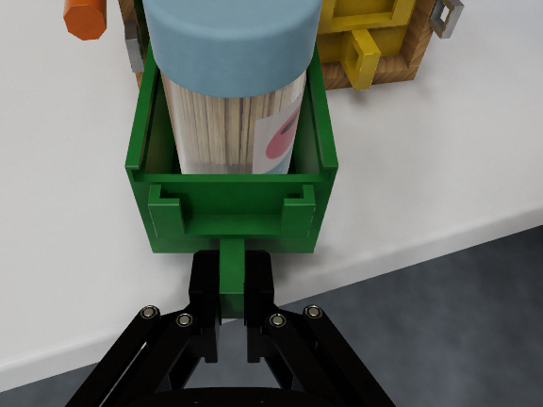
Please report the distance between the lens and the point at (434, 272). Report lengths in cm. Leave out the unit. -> 87.0
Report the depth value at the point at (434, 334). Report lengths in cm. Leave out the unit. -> 79.7
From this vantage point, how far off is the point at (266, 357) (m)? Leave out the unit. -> 0.127
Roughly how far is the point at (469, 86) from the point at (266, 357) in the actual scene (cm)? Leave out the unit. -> 19.3
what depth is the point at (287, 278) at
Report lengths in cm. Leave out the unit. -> 17.0
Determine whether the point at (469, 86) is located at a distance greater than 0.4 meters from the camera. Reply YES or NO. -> NO
